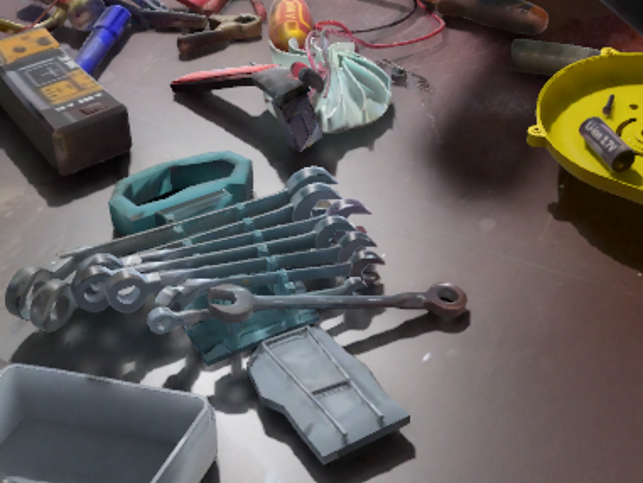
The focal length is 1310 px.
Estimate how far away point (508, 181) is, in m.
0.914
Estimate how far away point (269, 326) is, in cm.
79.2
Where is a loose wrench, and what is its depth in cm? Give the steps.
Location: (443, 309)
Edges: (233, 303), (467, 301)
Apparent size = sqrt((467 - 233)^2 + (303 - 301)^2) = 234 px
Real size ≈ 14.5 cm
Distance = focal length * real size / apparent size = 1310 * 14.5 / 234 = 81.2 cm
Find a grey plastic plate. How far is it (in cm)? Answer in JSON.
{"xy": [311, 394], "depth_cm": 73.2}
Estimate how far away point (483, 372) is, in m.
0.776
